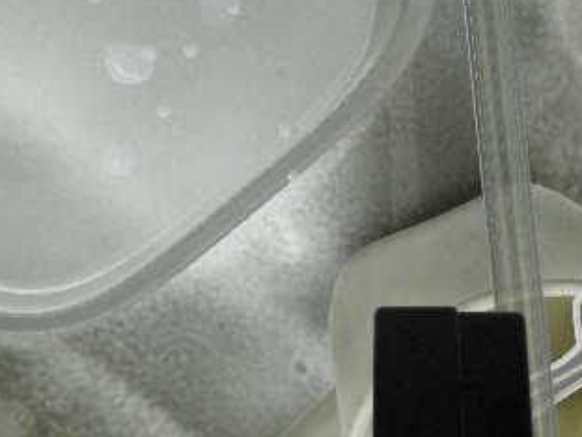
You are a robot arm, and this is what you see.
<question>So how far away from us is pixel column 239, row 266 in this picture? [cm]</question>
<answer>51.7 cm</answer>
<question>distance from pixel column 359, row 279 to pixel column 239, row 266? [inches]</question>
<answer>1.9 in</answer>
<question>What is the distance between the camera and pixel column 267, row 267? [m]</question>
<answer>0.518 m</answer>
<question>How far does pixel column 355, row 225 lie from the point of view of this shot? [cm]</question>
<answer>51.7 cm</answer>
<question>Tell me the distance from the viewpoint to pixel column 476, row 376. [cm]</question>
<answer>15.6 cm</answer>
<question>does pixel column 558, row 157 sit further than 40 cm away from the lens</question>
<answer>yes</answer>
